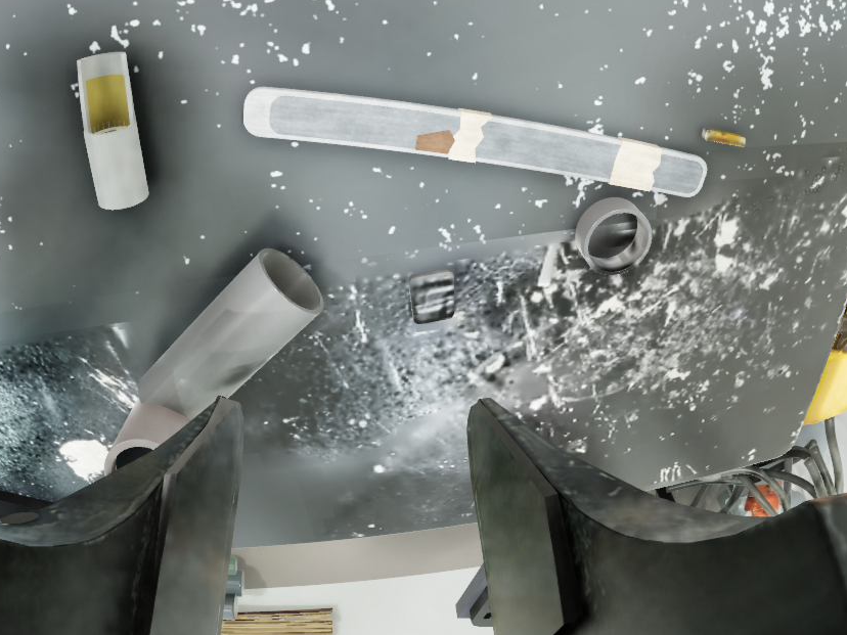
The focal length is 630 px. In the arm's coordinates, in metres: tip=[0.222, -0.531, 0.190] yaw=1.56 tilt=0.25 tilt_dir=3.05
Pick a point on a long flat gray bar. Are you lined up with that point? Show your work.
Long flat gray bar: pixel (529, 142)
Spot straight below the gripper: (342, 175)
Offset right in the image: about 0.074 m
Offset up in the image: about 0.017 m
Image right, in the arm's axes = (cos(yaw), sin(yaw)) = (cos(1.56), sin(1.56)) = (0.011, 1.000)
Image up, in the arm's axes = (-sin(yaw), cos(yaw)) = (-1.000, 0.011)
Move = offset right * image right + offset up * image up = 0.074 * (0.011, 1.000) + 0.017 * (-1.000, 0.011) = (-0.016, 0.074) m
New position = tip + move = (0.222, -0.531) + (-0.016, 0.074) = (0.206, -0.457) m
Length of the move = sqrt((-0.016)^2 + 0.074^2) = 0.076 m
Lined up (within 0.02 m)? 0.076 >= 0.02, so no
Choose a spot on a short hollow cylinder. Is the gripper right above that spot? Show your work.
Short hollow cylinder: pixel (104, 144)
Spot straight below the gripper: (342, 175)
Offset right in the image: about -0.088 m
Offset up in the image: about 0.024 m
Image right, in the arm's axes = (cos(yaw), sin(yaw)) = (cos(1.56), sin(1.56)) = (0.011, 1.000)
Image up, in the arm's axes = (-sin(yaw), cos(yaw)) = (-1.000, 0.011)
Move = offset right * image right + offset up * image up = -0.088 * (0.011, 1.000) + 0.024 * (-1.000, 0.011) = (-0.025, -0.088) m
New position = tip + move = (0.222, -0.531) + (-0.025, -0.088) = (0.197, -0.619) m
Length of the move = sqrt((-0.025)^2 + (-0.088)^2) = 0.091 m
Lined up (within 0.02 m)? 0.091 >= 0.02, so no
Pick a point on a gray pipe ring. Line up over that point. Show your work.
Gray pipe ring: pixel (597, 208)
Spot straight below the gripper: (342, 175)
Offset right in the image: about 0.109 m
Offset up in the image: about -0.011 m
Image right, in the arm's axes = (cos(yaw), sin(yaw)) = (cos(1.56), sin(1.56)) = (0.011, 1.000)
Image up, in the arm's axes = (-sin(yaw), cos(yaw)) = (-1.000, 0.011)
Move = offset right * image right + offset up * image up = 0.109 * (0.011, 1.000) + (-0.011) * (-1.000, 0.011) = (0.012, 0.109) m
New position = tip + move = (0.222, -0.531) + (0.012, 0.109) = (0.234, -0.422) m
Length of the move = sqrt(0.012^2 + 0.109^2) = 0.110 m
Lined up before the move (within 0.02 m)? 0.110 >= 0.02, so no
